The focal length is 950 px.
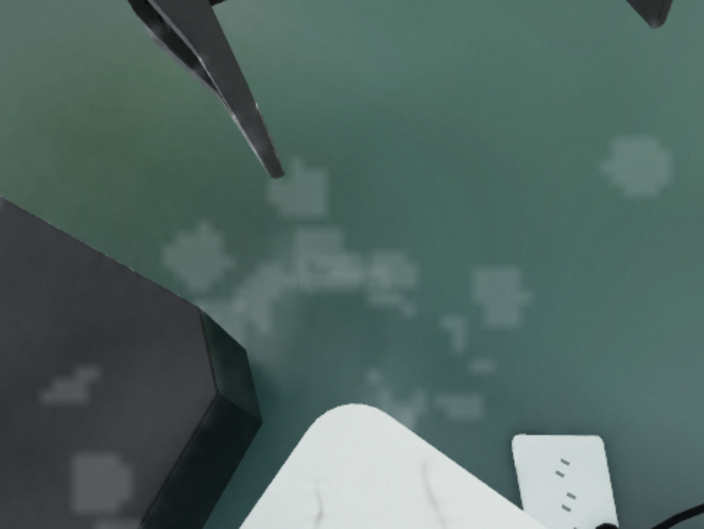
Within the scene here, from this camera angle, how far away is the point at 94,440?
0.92m

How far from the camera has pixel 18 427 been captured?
933 millimetres

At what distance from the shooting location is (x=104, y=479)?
0.91m

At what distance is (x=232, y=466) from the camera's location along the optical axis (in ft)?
3.56

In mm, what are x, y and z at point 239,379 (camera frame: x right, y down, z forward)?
(-122, 122, 1047)

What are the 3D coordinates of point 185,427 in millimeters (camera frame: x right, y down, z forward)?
(-156, 150, 914)

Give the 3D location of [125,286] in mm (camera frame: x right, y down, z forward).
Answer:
(-228, 21, 960)

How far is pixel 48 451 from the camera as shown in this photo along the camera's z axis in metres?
0.92

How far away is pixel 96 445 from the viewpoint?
3.015 feet

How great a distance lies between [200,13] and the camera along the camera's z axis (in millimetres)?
219

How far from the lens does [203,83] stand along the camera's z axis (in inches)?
10.08

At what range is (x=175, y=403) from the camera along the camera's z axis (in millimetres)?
921
